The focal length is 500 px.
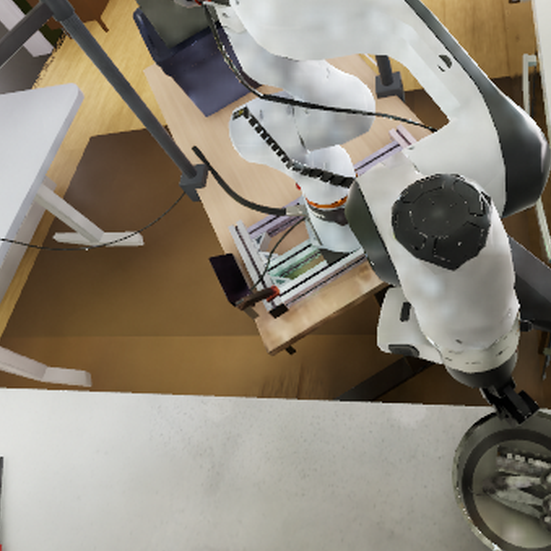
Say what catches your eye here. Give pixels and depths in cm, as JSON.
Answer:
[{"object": "steel pot", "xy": [472, 452], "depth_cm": 69.0}]

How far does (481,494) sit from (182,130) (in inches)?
50.99

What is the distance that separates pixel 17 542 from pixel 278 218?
789mm

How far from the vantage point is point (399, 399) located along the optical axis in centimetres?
167.9

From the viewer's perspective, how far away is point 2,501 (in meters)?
0.977

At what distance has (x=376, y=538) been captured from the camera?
0.703 m

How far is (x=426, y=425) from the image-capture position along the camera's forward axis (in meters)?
0.744

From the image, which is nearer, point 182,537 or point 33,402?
point 182,537

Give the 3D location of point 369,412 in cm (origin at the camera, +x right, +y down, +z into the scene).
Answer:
(15.7, 21.2, 78.7)

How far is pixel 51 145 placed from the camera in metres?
1.794

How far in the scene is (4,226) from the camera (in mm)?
1669

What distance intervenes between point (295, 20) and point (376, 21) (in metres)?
0.072

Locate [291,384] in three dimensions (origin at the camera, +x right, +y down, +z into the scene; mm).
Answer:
(81, 390, 1859)

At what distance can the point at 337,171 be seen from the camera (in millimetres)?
917

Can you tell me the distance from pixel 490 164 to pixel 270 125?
1.621ft

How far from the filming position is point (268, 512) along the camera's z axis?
78.0cm
